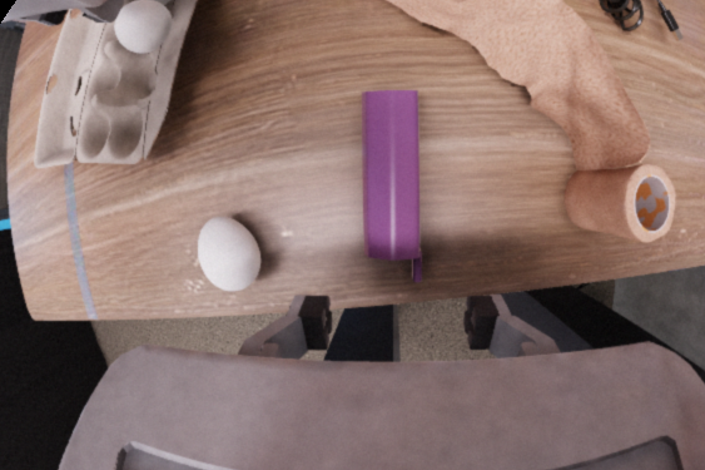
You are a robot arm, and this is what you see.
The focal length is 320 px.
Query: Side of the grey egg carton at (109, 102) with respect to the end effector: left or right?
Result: left
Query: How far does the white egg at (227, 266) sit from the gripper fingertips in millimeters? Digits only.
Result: 122
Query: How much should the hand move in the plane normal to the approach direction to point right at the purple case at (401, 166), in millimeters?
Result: right 3; up 45
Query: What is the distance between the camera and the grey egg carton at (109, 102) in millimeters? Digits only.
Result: 157
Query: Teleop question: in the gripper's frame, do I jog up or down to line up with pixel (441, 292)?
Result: down
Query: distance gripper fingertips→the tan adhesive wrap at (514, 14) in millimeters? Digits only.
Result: 218
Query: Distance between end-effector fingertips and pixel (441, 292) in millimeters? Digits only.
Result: 104
